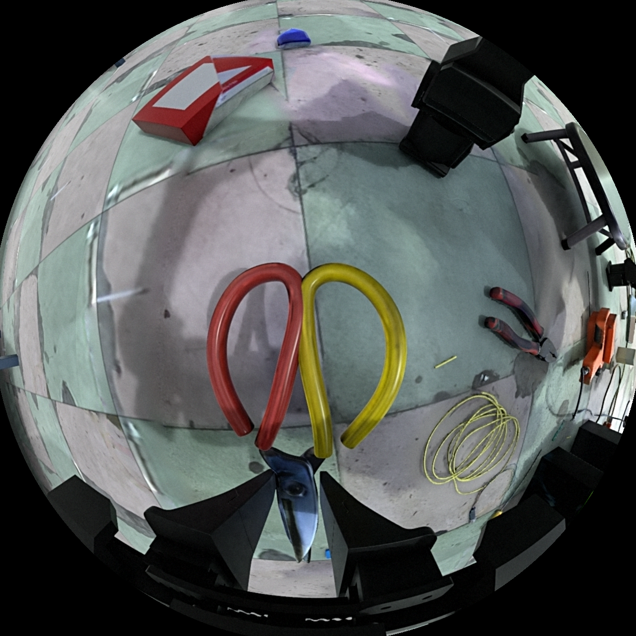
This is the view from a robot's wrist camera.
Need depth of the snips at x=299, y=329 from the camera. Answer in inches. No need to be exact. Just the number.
4
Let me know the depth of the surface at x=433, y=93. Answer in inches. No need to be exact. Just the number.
4
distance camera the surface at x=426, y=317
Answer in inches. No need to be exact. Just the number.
8
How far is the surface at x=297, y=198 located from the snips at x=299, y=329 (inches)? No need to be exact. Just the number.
6
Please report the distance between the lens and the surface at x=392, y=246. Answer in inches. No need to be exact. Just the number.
8
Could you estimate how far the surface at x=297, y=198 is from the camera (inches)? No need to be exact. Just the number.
8
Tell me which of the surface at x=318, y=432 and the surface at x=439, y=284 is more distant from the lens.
surface at x=439, y=284
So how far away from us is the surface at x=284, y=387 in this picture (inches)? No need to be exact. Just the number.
4
